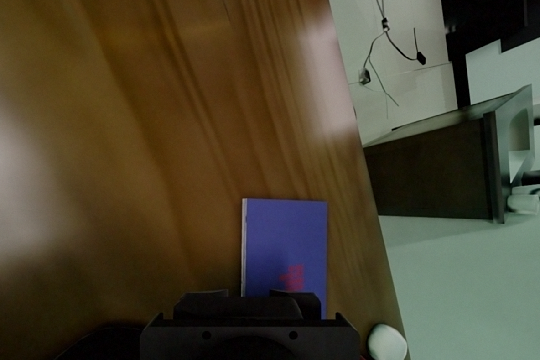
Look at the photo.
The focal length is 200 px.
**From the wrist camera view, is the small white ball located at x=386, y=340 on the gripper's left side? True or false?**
False

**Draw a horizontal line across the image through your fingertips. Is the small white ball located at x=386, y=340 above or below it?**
Below

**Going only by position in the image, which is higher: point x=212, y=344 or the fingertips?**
The fingertips

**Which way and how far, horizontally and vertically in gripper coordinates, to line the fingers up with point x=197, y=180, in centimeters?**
5.5 centimeters left, 11.4 centimeters up

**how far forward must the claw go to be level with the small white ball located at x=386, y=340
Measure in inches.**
6.2 inches

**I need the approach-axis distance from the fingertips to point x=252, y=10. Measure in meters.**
0.057 meters

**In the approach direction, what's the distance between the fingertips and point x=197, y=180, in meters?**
0.021 meters

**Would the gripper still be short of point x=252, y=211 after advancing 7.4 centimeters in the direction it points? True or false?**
False

